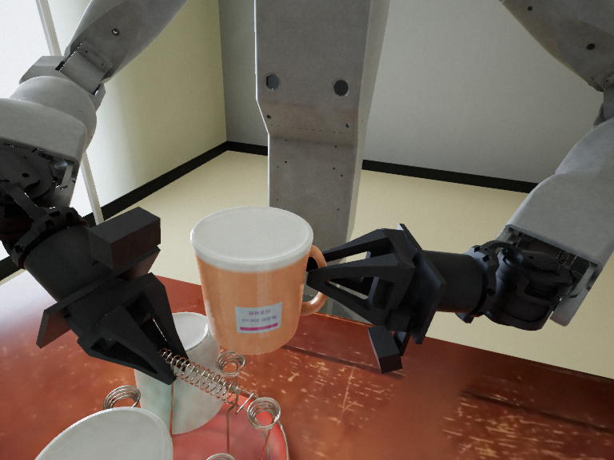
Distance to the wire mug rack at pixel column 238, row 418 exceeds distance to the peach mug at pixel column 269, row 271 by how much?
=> 6.6in
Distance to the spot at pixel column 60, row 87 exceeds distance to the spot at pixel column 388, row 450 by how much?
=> 3.1in
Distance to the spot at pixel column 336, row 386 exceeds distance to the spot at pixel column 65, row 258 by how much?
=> 7.4in
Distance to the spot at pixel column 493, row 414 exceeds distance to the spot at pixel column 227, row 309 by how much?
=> 6.8in
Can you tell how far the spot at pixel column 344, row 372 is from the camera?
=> 19.7in
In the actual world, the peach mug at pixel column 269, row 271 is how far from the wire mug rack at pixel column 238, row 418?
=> 10.3in
